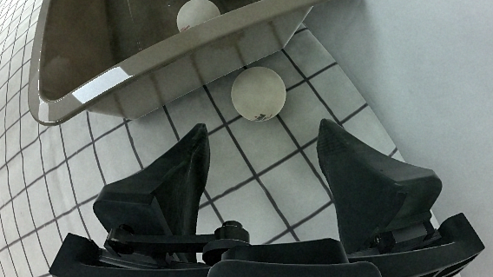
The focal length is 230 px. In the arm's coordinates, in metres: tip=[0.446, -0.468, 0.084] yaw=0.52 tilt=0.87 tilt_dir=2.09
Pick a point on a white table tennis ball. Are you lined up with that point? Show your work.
White table tennis ball: at (259, 83)
Where the gripper would land if lowered vertically: (263, 155)
Error right in the picture ≈ -0.001 m
Error up in the picture ≈ 0.039 m
Picture right, in the arm's axes = (cos(yaw), sin(yaw)) = (cos(0.52), sin(0.52)) = (0.868, 0.497)
Picture up, in the arm's axes = (-sin(yaw), cos(yaw)) = (-0.497, 0.868)
Move = error right × picture right + error up × picture up = -0.001 × (0.868, 0.497) + 0.039 × (-0.497, 0.868) = (-0.020, 0.033) m
Goal = tip + move = (0.446, -0.468) + (-0.020, 0.033) = (0.426, -0.435) m
Length of the move = √((-0.020)² + 0.033²) = 0.039 m
Lined up (within 0.02 m)? 0.039 ≥ 0.02, so no
